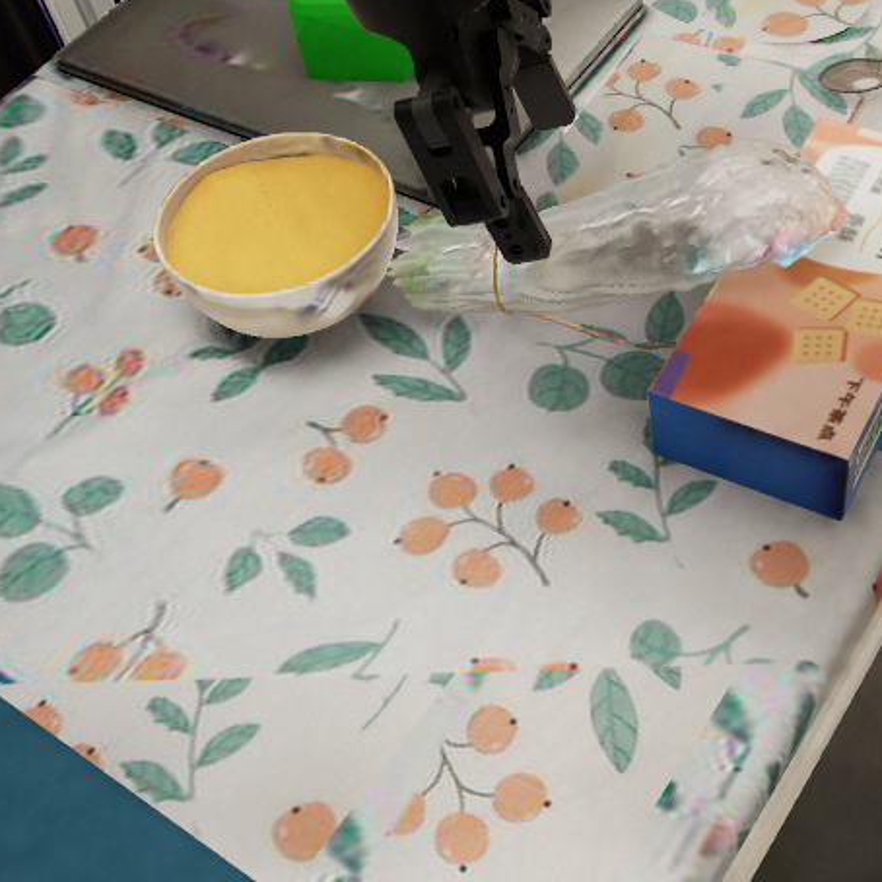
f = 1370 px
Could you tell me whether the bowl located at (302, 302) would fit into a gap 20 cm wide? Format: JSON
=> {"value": true}
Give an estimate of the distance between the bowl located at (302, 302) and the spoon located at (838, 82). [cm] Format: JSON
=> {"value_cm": 34.3}
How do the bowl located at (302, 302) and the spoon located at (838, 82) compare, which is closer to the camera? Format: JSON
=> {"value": "bowl"}
